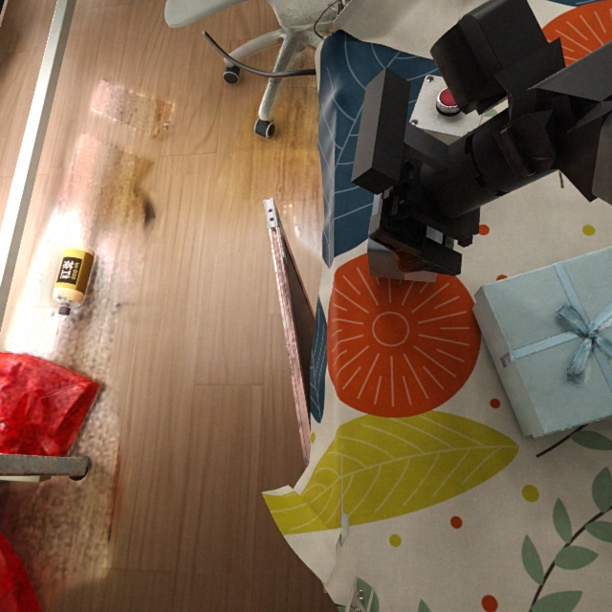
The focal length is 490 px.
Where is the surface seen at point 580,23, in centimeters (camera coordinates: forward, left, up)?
(65.4, -36.4, 37.4)

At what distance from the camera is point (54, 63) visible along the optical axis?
162.0 centimetres

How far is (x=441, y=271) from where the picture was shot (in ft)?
1.54

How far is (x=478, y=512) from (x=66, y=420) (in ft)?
3.89

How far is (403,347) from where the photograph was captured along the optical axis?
54.9 cm

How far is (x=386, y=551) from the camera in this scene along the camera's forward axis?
486 mm

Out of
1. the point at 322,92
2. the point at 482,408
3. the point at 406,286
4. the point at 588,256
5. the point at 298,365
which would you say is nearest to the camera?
the point at 588,256

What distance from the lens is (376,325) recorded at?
0.56 m

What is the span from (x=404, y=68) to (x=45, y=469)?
1130mm

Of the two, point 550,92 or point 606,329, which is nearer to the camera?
point 550,92

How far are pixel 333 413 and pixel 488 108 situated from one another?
1.151 ft

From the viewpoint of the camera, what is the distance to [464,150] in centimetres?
37.4

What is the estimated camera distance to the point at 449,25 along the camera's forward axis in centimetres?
67.8

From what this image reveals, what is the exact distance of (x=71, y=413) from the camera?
135.0cm

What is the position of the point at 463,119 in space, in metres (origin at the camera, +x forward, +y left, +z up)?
(0.538, -0.171, 0.203)

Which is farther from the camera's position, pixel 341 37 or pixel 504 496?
pixel 341 37

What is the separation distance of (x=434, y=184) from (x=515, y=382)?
8.11 inches
